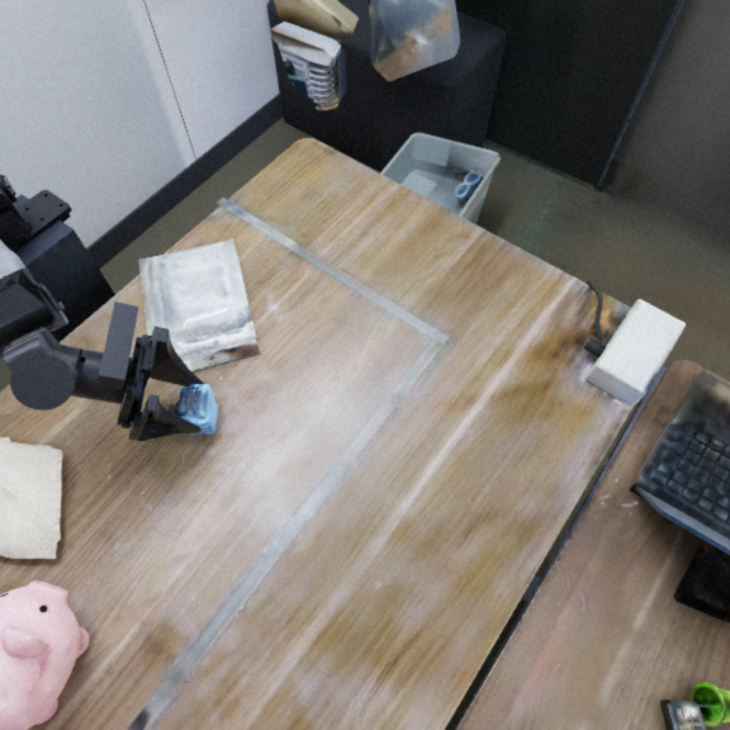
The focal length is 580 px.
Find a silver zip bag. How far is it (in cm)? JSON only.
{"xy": [180, 283], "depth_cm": 89.3}
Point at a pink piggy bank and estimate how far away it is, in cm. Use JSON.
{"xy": [36, 625], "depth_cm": 58.3}
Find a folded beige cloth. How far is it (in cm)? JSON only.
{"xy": [13, 487], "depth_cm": 73.2}
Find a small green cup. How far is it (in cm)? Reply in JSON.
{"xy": [715, 709], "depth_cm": 65.6}
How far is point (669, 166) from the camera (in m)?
2.005
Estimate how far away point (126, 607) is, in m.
0.686
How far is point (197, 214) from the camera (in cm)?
215.7
